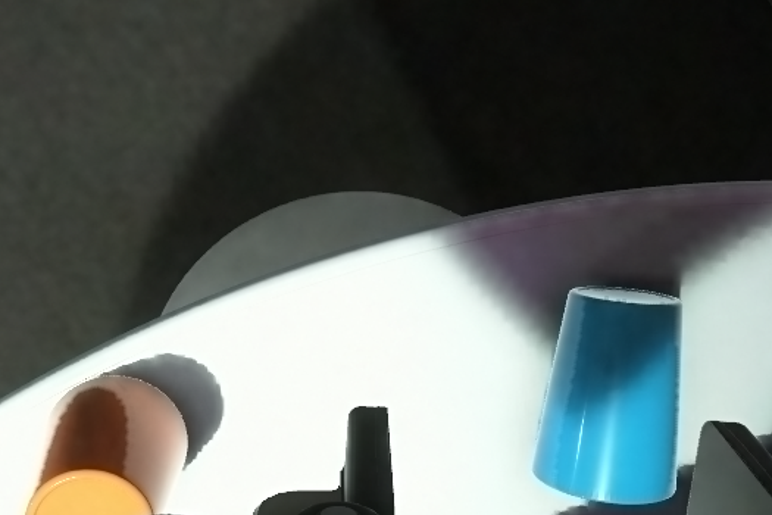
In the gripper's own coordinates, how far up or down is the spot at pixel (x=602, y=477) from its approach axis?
For the arm to point straight at the spot at pixel (x=602, y=477), its up/down shift in the gripper's frame is 2 inches down.
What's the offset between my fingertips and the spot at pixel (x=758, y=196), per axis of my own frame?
3 inches to the right, 1 inch up, 5 inches forward.
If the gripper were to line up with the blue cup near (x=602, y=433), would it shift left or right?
Right.
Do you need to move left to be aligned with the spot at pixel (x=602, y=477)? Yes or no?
No.
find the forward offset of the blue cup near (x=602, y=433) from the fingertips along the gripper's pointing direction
3 inches.
